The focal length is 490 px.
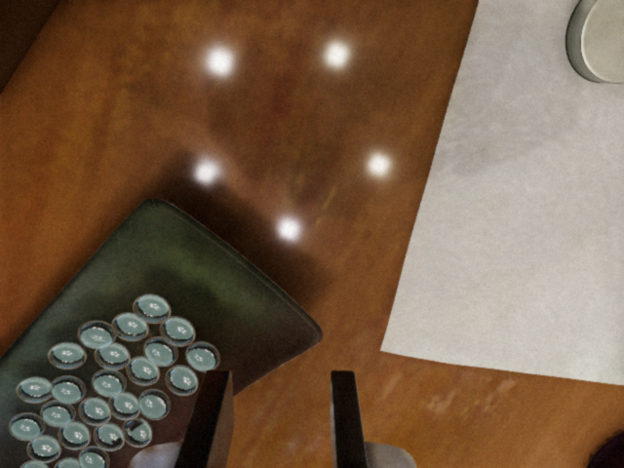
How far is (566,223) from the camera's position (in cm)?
24.4

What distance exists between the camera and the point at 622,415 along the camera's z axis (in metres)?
0.301

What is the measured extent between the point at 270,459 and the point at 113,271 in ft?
0.536

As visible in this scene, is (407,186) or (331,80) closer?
(331,80)

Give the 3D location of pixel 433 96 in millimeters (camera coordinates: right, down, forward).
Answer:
(54, -62, 217)

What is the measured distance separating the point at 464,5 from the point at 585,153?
9.1 cm

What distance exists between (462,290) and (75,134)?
20.4cm

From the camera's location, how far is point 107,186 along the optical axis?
0.752 feet

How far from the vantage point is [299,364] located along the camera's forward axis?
27.6 centimetres

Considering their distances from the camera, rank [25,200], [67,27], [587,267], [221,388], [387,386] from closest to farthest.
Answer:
[221,388] < [67,27] < [25,200] < [587,267] < [387,386]

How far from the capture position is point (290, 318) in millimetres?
224

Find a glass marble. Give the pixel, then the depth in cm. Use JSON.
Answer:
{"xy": [150, 305], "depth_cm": 22.9}

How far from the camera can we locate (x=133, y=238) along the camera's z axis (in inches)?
8.17

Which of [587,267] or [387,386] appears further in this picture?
[387,386]

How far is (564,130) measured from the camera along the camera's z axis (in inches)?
8.84

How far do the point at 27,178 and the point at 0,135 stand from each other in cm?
2.2

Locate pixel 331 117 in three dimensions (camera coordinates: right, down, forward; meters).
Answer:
(0.009, -0.053, 0.220)

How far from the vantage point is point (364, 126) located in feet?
0.728
